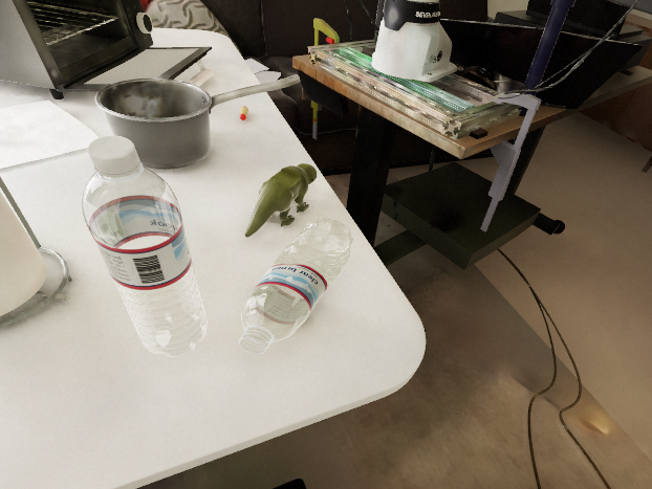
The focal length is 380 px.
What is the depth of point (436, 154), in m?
2.240
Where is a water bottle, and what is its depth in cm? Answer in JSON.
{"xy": [173, 309], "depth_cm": 32.3}
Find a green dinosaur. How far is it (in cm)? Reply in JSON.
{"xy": [279, 189], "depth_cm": 49.2}
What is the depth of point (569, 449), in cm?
116.0
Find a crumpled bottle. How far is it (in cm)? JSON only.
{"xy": [311, 278], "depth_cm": 39.4}
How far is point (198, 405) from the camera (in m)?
0.337
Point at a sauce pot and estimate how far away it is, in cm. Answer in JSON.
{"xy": [182, 119], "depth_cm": 53.7}
